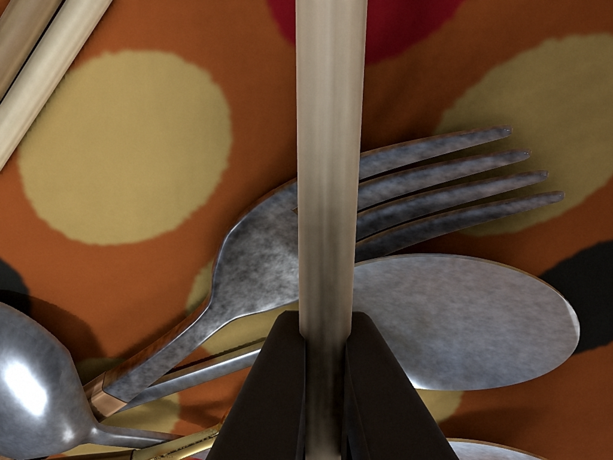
- Depth reading at the pale chopstick @ (52, 53) (millimeters)? Return JSON.
- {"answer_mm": 98}
- Depth reading at the fork @ (261, 245) (millimeters)? Return JSON.
- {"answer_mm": 122}
- Depth reading at pixel (307, 197) (millimeters)? Return JSON.
- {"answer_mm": 64}
- Depth reading at pixel (161, 371) (millimeters)? Return JSON.
- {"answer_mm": 136}
- Depth reading at pixel (460, 370) (millimeters)? Return JSON.
- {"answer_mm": 134}
- Depth reading at pixel (131, 64) (millimeters)? Return JSON.
- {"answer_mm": 104}
- i need the depth for pixel (321, 300)
(in millimeters) Return JSON.
- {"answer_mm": 71}
